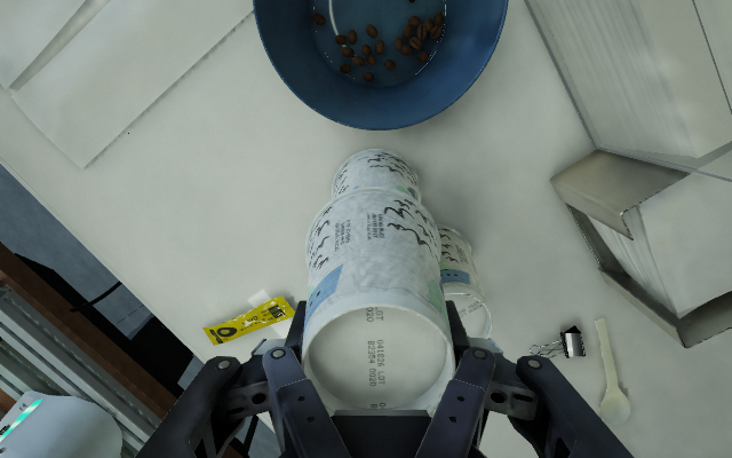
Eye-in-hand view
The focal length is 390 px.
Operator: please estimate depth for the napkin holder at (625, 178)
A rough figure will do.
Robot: Roughly 30 centimeters.
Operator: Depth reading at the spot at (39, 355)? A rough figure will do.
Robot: Depth: 57 centimeters.
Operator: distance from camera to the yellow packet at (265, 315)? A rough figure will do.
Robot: Maybe 42 centimeters.
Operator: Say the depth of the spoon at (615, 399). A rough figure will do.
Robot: Maybe 47 centimeters.
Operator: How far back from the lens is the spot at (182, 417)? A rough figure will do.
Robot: That's 12 centimeters.
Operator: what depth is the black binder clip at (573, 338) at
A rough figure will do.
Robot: 43 centimeters.
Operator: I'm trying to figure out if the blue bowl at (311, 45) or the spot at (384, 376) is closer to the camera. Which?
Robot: It looks like the spot at (384, 376) is nearer.
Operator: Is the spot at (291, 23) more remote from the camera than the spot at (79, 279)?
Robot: no
